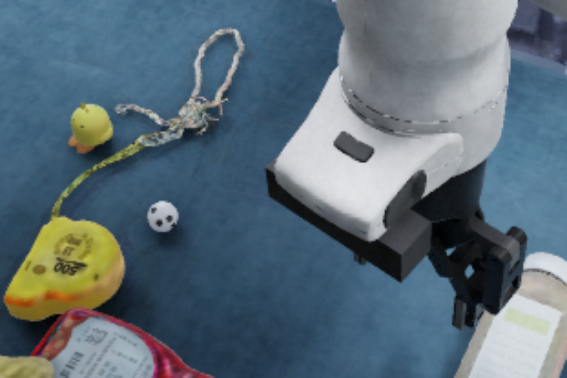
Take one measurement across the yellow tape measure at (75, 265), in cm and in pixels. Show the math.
Physical size ~ 7.6 cm
Edge pixels: (45, 319), (99, 224)
Apparent size = sqrt((99 - 45)**2 + (319 - 224)**2) = 109 px
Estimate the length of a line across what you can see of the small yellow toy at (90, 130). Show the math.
Physical size ~ 4.0 cm
Edge pixels: (89, 151), (93, 104)
Apparent size = sqrt((93 - 89)**2 + (151 - 104)**2) = 47 px
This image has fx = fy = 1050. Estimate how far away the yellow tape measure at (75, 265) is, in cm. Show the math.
Distance from the camera = focal length * physical size / apparent size = 1050 * 7.6 / 109 = 73.2 cm
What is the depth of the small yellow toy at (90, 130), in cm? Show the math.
Distance from the camera = focal length * physical size / apparent size = 1050 * 4.0 / 47 = 89.4 cm
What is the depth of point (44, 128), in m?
0.889
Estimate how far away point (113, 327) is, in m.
0.706
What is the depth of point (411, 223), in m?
0.528
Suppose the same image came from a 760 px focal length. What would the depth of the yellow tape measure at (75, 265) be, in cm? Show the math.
Distance from the camera = focal length * physical size / apparent size = 760 * 7.6 / 109 = 53.0 cm
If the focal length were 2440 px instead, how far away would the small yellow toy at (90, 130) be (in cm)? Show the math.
Distance from the camera = focal length * physical size / apparent size = 2440 * 4.0 / 47 = 207.7 cm
